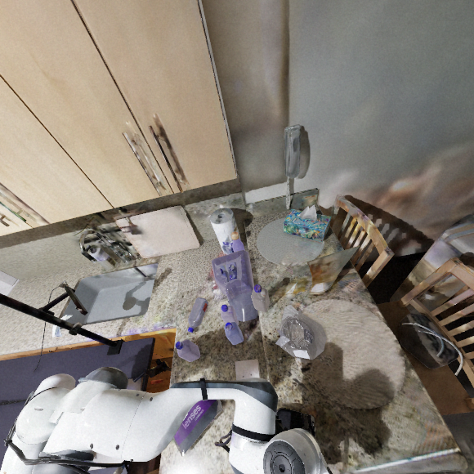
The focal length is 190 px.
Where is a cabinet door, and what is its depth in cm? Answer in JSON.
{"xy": [21, 157], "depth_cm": 65.6}
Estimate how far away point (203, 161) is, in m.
0.710
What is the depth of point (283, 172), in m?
1.103
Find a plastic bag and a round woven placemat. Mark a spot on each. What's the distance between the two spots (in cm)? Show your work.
Plastic bag: pixel (310, 342), depth ≈ 74.2 cm
Round woven placemat: pixel (360, 358), depth ≈ 70.3 cm
Gap in the image plane ≈ 17.1 cm
Depth gap = 74.2 − 70.3 = 3.9 cm
Total distance = √(gap in the image plane² + depth gap²) = √(17.1² + 3.9²) = 17.5 cm
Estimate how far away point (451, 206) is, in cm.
139.4
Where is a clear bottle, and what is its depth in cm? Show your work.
Position in the image: (199, 303)
Opposite edges: (191, 327), (203, 298)
Apparent size = √((203 − 191)² + (327 − 298)²) = 31 px
Actual size ≈ 15.9 cm
Distance = focal length × actual size ÷ apparent size = 190 × 15.9 ÷ 31 = 97.5 cm
